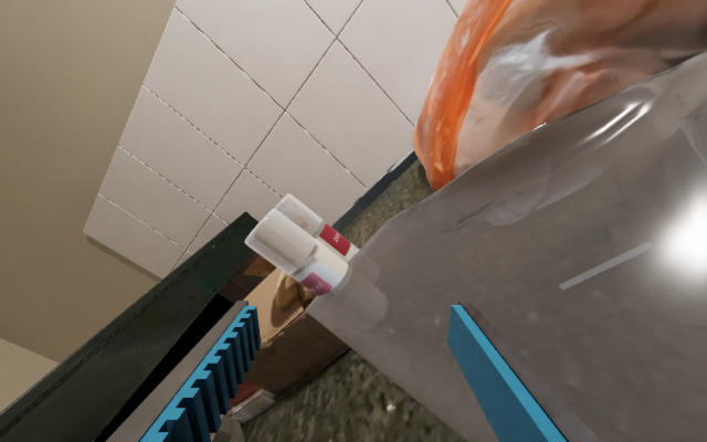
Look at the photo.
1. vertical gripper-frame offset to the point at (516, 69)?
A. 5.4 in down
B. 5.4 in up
B. 5.4 in up
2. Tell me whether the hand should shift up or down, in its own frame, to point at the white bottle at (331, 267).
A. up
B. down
B. down
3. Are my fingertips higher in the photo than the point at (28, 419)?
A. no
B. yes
B. yes
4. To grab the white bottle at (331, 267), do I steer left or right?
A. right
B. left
B. left
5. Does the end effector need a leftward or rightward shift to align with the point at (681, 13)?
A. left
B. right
B. right
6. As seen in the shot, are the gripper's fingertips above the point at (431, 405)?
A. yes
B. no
A. yes
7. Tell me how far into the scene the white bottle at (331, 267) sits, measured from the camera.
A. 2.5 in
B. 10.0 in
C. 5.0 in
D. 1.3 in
B. 10.0 in
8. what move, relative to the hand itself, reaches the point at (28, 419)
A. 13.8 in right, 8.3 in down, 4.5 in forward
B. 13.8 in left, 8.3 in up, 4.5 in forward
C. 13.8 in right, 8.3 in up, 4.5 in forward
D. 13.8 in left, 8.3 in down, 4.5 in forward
D. 13.8 in left, 8.3 in down, 4.5 in forward
